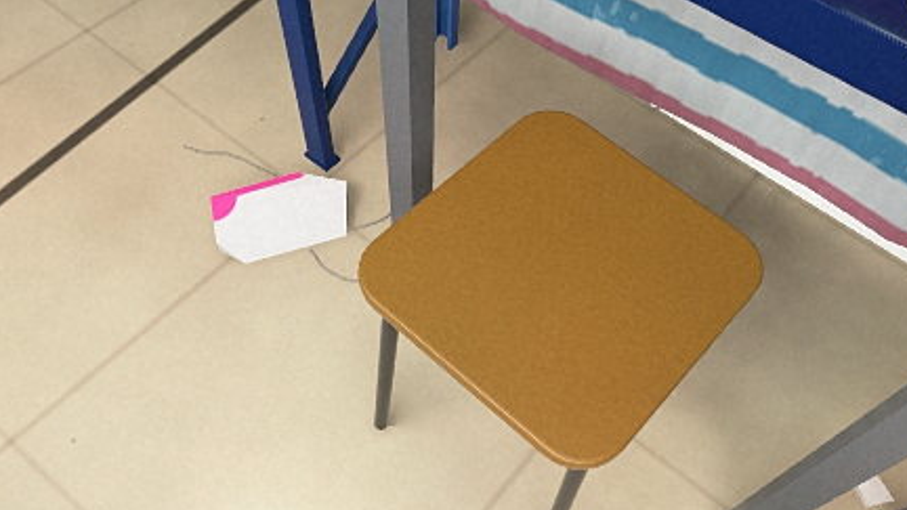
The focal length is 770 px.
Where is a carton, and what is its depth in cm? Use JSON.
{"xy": [271, 225], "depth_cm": 129.8}
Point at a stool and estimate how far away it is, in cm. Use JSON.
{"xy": [500, 250], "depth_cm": 82.2}
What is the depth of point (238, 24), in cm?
155.3
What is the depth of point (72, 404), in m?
1.155
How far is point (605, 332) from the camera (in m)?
0.786
